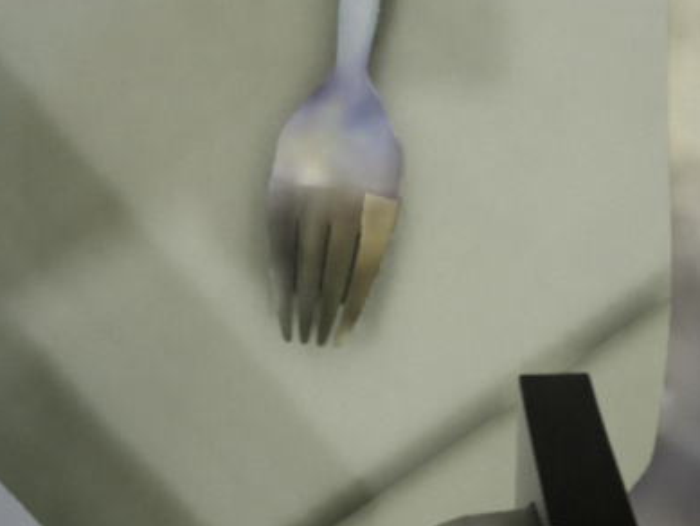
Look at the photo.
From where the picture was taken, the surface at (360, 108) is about 40.5 centimeters away.
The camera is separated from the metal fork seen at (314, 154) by 41.1 centimeters.
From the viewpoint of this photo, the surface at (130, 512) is 44.9 centimeters away.
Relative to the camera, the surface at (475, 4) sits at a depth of 40.0 centimeters.
